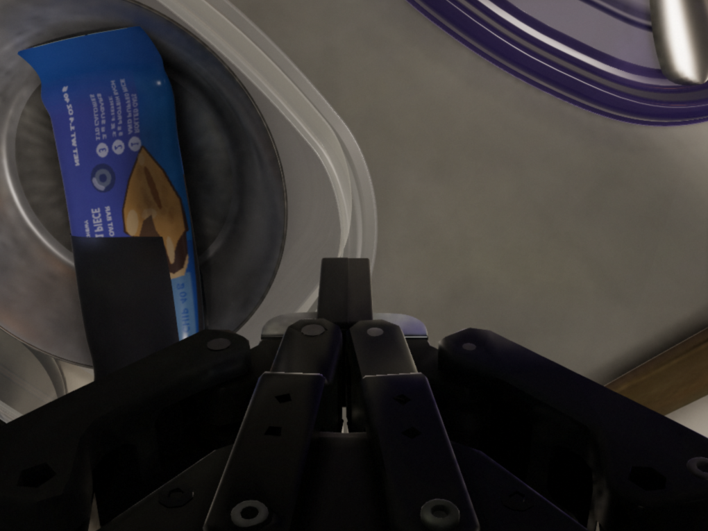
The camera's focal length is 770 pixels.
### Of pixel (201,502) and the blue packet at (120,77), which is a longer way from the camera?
Measured from the camera, the farther of pixel (201,502) and the blue packet at (120,77) is the blue packet at (120,77).

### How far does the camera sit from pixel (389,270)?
Seen from the camera, pixel (389,270) lies at a depth of 28.6 cm.

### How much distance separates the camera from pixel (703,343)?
The depth of pixel (703,343) is 27.2 cm.

